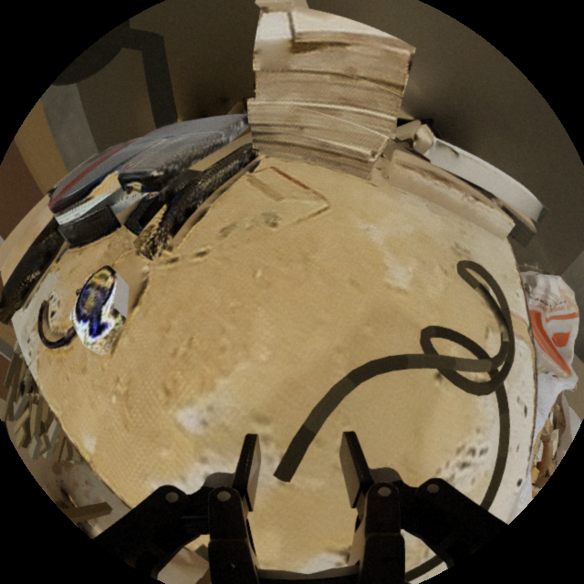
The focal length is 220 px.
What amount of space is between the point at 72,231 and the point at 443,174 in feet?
1.726

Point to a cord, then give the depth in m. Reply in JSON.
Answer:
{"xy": [491, 368], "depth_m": 0.105}

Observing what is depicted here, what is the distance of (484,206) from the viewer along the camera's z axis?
206mm

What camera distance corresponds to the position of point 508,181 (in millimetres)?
192

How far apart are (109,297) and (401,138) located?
430 millimetres

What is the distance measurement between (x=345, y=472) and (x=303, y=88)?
345 mm

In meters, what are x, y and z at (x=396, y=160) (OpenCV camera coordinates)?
(0.143, -0.180, 0.238)

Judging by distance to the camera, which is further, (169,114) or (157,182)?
(169,114)

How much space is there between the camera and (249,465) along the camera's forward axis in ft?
0.229

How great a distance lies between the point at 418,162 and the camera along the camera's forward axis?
0.800ft

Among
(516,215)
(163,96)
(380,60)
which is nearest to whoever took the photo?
(380,60)

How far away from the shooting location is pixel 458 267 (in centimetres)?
17.3

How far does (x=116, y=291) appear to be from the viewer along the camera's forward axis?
14.0 centimetres

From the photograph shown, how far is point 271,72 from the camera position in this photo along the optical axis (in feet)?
0.546

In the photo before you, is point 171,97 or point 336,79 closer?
point 336,79

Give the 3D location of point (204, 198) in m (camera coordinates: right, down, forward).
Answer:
(-0.095, -0.102, 0.211)

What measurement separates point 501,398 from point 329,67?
0.363m

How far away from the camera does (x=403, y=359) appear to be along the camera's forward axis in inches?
4.51
